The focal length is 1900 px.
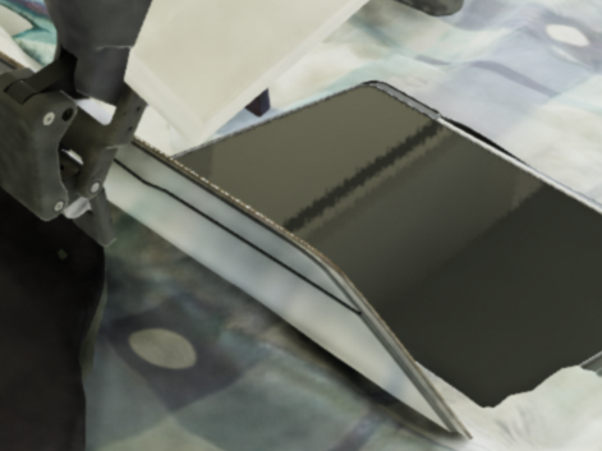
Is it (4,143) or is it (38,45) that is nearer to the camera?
(4,143)

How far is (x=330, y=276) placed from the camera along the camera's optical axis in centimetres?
79.0

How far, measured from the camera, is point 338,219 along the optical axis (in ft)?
3.673

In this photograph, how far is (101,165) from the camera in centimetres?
75.5

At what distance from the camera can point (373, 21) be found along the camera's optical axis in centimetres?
140.0

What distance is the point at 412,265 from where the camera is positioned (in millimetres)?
1089

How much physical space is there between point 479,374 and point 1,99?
1.254 feet

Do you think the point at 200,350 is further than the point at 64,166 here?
Yes

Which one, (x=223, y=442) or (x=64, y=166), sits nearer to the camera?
(x=64, y=166)

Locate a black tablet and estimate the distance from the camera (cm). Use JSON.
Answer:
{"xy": [272, 214], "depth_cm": 111.4}

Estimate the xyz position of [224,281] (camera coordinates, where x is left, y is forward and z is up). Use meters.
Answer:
(0.041, 1.020, -0.030)

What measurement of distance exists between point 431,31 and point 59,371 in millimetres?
595

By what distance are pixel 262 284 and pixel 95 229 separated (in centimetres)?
16.6

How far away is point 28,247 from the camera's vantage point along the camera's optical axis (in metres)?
0.973

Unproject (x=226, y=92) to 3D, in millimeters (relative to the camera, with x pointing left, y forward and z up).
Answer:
(24, 627, 44)

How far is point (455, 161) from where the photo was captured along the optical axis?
47.10 inches

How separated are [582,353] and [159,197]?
26.8cm

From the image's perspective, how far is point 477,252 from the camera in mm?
1111
